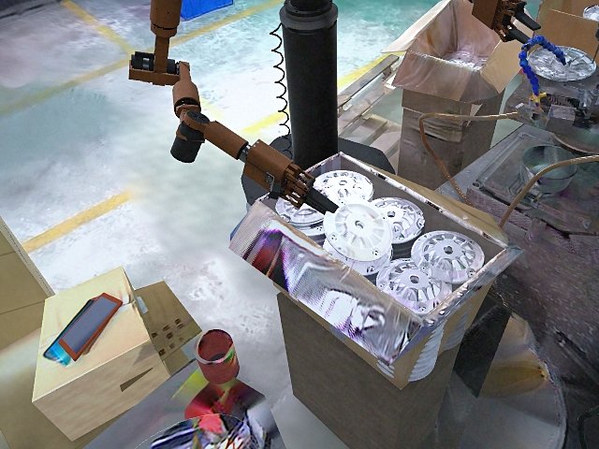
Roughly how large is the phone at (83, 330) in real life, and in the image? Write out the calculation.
Physical size ≈ 15.9 cm
Endpoints: (66, 351), (112, 296)
Apparent size = √((112 - 66)² + (351 - 296)²) = 72 px
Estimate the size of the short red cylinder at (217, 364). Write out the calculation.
Physical size ≈ 11.2 cm
Endpoints: (208, 330), (223, 383)
Apparent size = √((223 - 208)² + (383 - 330)²) = 55 px
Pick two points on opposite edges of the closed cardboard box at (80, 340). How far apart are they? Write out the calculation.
Physical size ≈ 33.0 cm
Endpoints: (59, 292), (114, 417)
Apparent size = √((114 - 59)² + (417 - 292)²) = 137 px
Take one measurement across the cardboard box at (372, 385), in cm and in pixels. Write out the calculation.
Physical size ≈ 45.2 cm
Endpoints: (288, 362), (440, 405)
Apparent size = √((440 - 288)² + (405 - 362)²) = 158 px
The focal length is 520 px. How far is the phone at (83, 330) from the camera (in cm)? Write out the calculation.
Depth = focal length × physical size / apparent size = 520 × 15.9 / 72 = 114.8 cm
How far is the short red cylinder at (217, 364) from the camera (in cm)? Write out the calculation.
Depth = focal length × physical size / apparent size = 520 × 11.2 / 55 = 105.9 cm
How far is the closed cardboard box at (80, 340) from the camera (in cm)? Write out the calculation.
Depth = focal length × physical size / apparent size = 520 × 33.0 / 137 = 125.3 cm
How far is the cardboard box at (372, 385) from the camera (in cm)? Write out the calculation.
Depth = focal length × physical size / apparent size = 520 × 45.2 / 158 = 148.8 cm
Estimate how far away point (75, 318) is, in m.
1.226
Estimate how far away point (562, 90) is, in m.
1.110
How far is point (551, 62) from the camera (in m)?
1.156
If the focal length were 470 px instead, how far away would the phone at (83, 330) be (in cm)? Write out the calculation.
Depth = focal length × physical size / apparent size = 470 × 15.9 / 72 = 103.8 cm
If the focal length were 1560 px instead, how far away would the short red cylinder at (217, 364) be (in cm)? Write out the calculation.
Depth = focal length × physical size / apparent size = 1560 × 11.2 / 55 = 317.7 cm
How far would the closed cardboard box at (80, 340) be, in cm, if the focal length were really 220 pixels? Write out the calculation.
Depth = focal length × physical size / apparent size = 220 × 33.0 / 137 = 53.0 cm
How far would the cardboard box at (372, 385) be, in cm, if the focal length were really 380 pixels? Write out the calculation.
Depth = focal length × physical size / apparent size = 380 × 45.2 / 158 = 108.7 cm
